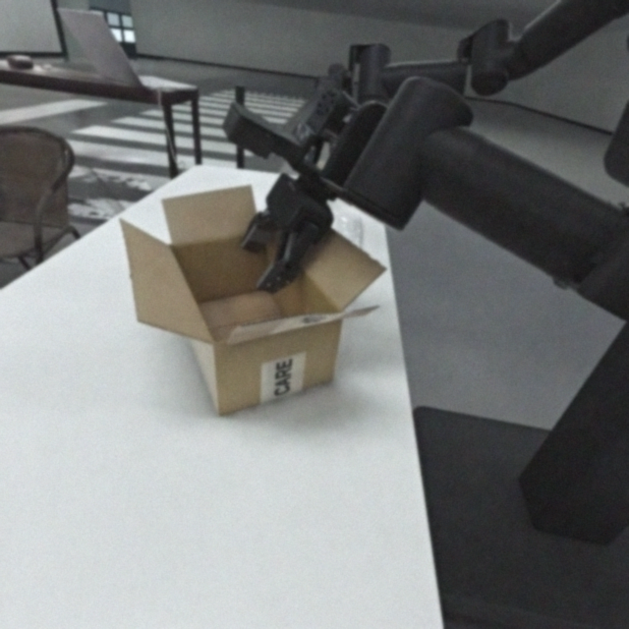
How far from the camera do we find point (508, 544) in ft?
2.892

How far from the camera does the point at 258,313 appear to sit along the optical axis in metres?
0.555

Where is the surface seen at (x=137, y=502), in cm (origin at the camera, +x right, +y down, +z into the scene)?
(-15.1, 16.0, 32.2)

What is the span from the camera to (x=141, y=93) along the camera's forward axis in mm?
1524

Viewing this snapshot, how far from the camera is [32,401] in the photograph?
15.66 inches

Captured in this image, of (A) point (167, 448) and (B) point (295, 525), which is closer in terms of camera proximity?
(B) point (295, 525)

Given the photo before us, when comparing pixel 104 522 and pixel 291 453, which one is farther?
pixel 291 453

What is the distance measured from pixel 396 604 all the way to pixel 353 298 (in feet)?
0.864

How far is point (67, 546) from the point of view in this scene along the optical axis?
0.950 ft

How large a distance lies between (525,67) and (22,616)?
1081 mm

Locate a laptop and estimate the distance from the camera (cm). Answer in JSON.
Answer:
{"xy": [92, 33], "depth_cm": 141.3}

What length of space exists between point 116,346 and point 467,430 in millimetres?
1028

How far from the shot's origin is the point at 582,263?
1.037 feet

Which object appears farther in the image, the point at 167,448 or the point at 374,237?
the point at 374,237

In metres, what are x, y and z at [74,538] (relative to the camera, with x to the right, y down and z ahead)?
(-0.187, 0.174, 0.295)

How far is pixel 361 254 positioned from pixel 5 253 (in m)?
1.474

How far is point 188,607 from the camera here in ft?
0.870

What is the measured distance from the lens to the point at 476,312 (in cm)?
218.0
